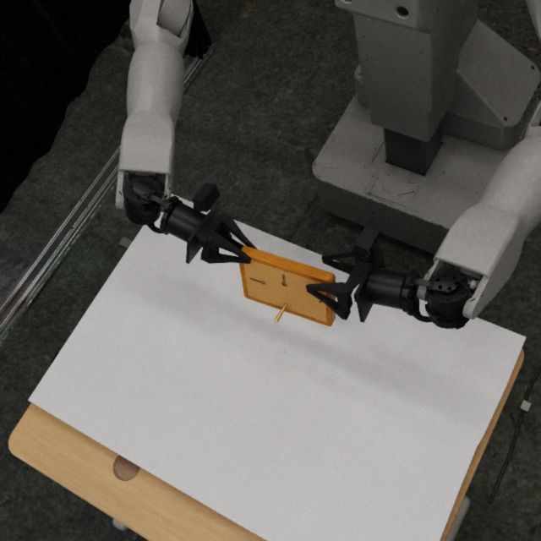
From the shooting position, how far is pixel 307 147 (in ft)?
7.869

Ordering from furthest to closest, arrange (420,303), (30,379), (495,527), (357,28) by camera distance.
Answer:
(30,379) > (495,527) > (357,28) > (420,303)

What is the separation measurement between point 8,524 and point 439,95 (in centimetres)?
165.7

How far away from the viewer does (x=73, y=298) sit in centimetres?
233.3

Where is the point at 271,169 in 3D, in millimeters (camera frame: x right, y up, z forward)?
(4, 336, 2390)

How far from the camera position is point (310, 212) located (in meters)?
2.289

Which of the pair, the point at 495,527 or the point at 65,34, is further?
the point at 65,34

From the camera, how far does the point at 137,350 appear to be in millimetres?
1388

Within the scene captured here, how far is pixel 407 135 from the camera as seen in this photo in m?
1.825

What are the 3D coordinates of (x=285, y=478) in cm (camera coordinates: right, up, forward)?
(2.5, -35.6, 122.6)

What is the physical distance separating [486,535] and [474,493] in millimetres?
104

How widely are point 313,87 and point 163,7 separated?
119.3cm

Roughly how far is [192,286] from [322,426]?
38.3 cm

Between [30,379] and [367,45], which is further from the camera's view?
[30,379]

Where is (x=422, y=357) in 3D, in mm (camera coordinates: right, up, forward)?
(268, -153, 1269)

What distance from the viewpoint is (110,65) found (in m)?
2.744

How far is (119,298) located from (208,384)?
0.885 ft

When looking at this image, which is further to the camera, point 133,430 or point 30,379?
point 30,379

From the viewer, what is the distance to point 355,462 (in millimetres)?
1214

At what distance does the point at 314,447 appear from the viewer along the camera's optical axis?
123.9 centimetres

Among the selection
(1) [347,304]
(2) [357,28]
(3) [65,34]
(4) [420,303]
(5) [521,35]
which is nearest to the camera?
(1) [347,304]

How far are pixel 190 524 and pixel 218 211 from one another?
54.7 cm

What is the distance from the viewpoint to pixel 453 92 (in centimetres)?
182.0
